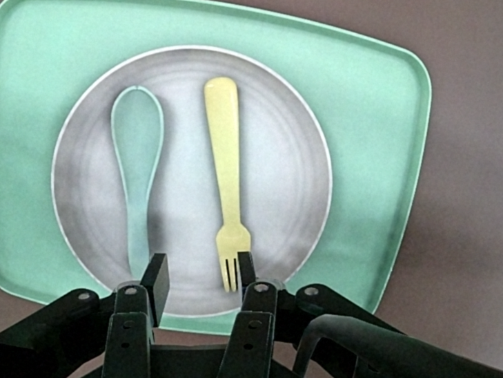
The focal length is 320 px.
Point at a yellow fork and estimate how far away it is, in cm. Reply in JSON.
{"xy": [220, 117], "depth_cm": 21.3}
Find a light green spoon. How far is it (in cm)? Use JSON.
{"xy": [147, 129], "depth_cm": 21.8}
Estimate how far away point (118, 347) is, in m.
0.07
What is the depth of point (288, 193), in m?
0.23
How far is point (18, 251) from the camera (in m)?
0.24
